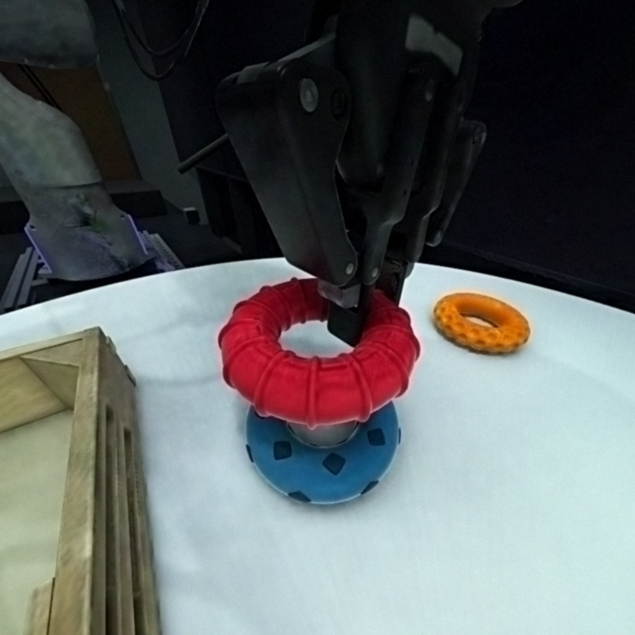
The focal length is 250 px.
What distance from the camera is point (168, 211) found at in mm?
1093

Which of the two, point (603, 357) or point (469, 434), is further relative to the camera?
point (603, 357)

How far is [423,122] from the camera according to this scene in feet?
0.274

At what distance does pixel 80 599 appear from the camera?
70 millimetres

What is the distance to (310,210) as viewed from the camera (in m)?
0.071

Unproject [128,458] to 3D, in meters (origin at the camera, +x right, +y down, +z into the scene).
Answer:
(-0.104, 0.079, 0.140)

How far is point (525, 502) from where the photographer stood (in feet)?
0.445

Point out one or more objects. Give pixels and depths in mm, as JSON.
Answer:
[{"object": "red ring", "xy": [365, 380], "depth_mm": 90}, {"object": "blue ring", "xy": [312, 481], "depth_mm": 121}, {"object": "orange ring", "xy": [455, 327], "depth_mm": 241}]

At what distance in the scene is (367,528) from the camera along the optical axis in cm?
12.6

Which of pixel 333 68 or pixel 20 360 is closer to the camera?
pixel 333 68

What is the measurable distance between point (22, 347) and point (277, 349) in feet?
0.539

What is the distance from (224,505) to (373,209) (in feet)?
0.531

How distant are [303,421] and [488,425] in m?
0.156

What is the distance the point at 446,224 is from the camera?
0.465ft

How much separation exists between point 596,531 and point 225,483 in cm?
20.0

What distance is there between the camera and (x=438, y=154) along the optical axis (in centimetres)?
10.1

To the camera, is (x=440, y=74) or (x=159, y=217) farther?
(x=159, y=217)

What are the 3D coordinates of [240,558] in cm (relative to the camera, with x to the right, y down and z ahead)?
(-3.6, 11.4, 11.6)
